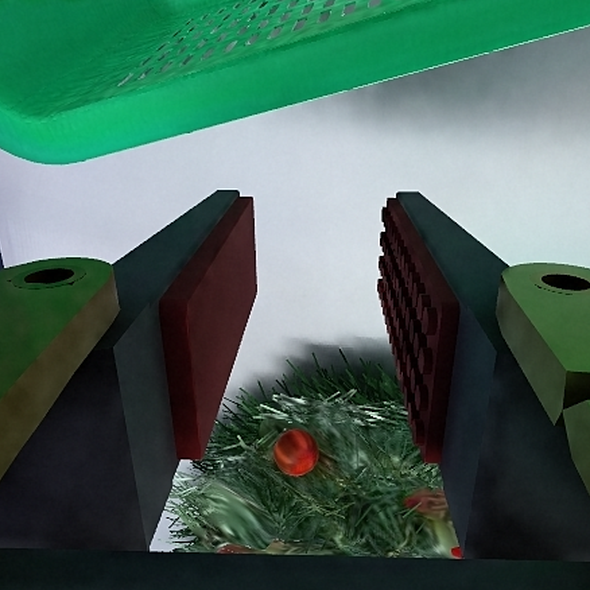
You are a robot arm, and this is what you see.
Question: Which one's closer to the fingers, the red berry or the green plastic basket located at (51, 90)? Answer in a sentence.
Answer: Weighing the red berry against the green plastic basket, the one closer to the hand is the green plastic basket.

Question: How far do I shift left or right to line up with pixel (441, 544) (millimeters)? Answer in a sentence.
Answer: The lateral offset of pixel (441, 544) from the gripper fingertips is 72 mm to the right.

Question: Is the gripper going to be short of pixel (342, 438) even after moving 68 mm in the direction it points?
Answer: yep

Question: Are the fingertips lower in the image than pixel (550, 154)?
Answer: Yep.

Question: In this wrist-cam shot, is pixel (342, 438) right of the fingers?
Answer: yep

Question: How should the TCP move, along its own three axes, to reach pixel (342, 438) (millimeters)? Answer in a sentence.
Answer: In the end effector's own frame, reaching pixel (342, 438) takes a move of 11 mm to the right, 136 mm down and 115 mm forward.

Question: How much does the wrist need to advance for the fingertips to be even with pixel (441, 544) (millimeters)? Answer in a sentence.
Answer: In the gripper's forward direction, the gap from the tips to pixel (441, 544) measures 124 mm.

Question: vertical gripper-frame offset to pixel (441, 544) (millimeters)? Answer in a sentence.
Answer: The gripper's vertical error to pixel (441, 544), expressed in its own frame, is 219 mm down.

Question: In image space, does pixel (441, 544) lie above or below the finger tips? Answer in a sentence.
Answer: Pixel (441, 544) appears below the finger tips in the picture.

